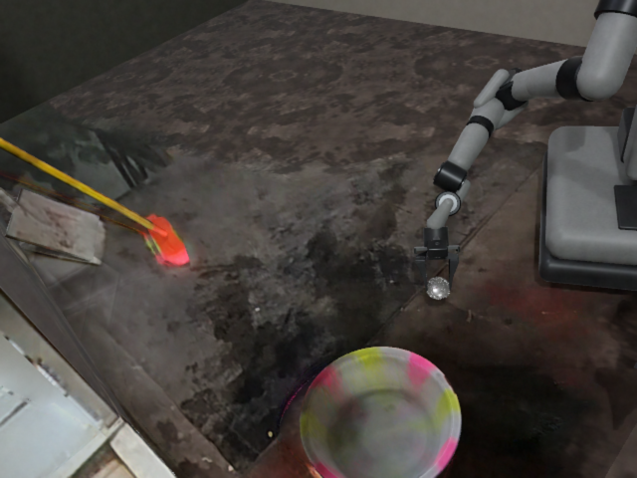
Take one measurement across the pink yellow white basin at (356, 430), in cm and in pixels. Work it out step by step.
Real size: about 31.7 cm
Edge pixels: (299, 412), (460, 412)
Size in the image = 460 - 299 = 161 px
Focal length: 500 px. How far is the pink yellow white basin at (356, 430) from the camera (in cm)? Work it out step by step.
Distance from the camera = focal length * real size / size in the image = 500 * 31.7 / 161 = 98.4 cm
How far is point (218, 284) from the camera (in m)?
1.495
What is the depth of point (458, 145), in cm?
117.0
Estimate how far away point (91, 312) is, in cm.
151.5
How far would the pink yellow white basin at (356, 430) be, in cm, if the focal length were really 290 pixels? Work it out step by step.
Distance from the camera = focal length * real size / size in the image = 290 * 31.7 / 161 = 57.1 cm
